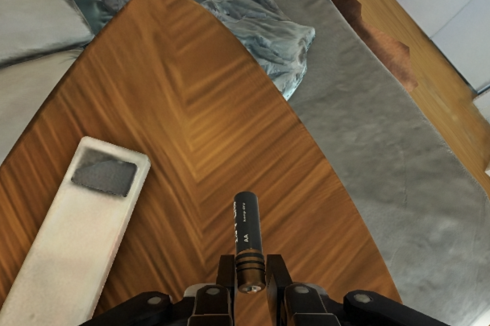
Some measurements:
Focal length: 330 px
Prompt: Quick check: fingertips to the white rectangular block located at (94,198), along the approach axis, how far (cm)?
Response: about 5.3 centimetres

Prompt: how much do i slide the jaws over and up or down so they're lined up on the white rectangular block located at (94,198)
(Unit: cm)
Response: left: 9.5 centimetres; up: 2.8 centimetres

